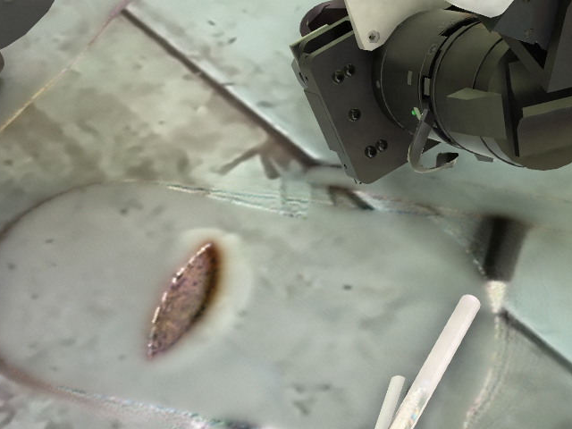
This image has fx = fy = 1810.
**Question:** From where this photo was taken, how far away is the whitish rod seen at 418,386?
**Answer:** 77.1cm

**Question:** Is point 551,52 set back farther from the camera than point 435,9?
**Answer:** no

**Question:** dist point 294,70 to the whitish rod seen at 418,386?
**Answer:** 19.7cm

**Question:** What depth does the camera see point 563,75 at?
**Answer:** 68.2cm

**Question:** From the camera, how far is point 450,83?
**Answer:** 73.6cm

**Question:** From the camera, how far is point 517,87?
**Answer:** 70.9cm

